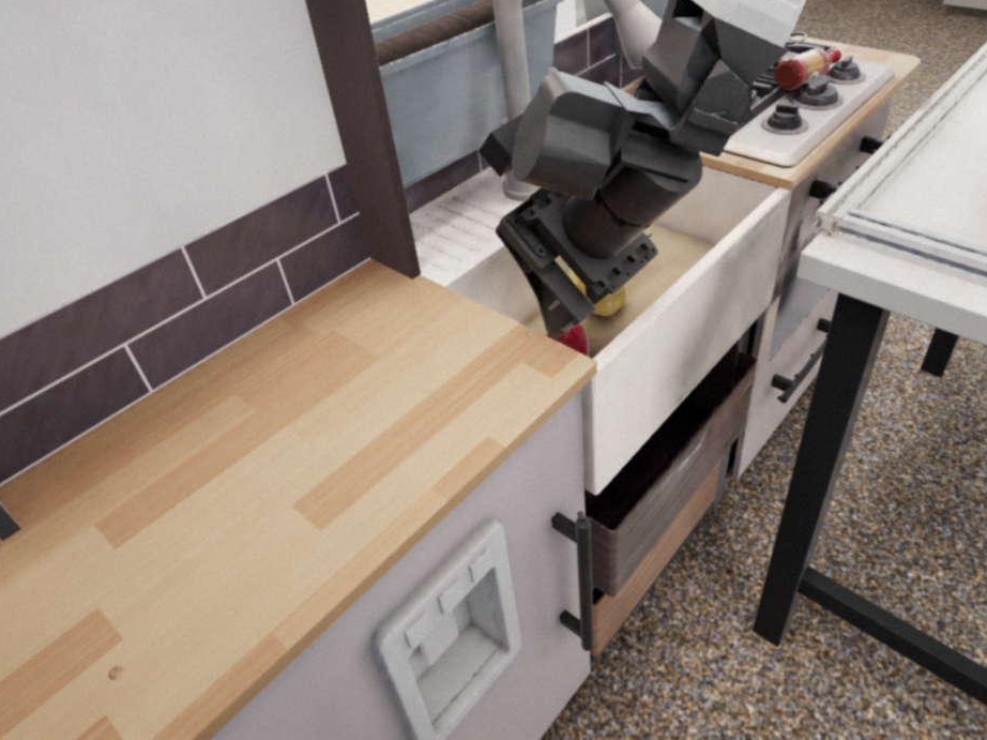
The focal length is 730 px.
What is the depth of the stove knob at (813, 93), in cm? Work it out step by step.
Actual size ~ 4.7 cm
Endpoints: (795, 100), (834, 87)
Apparent size = sqrt((834 - 795)**2 + (100 - 87)**2) = 41 px
Distance = focal length * actual size / apparent size = 730 * 4.7 / 41 = 83.7 cm
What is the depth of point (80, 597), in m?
0.411
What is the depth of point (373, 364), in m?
0.547
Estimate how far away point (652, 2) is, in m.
0.827
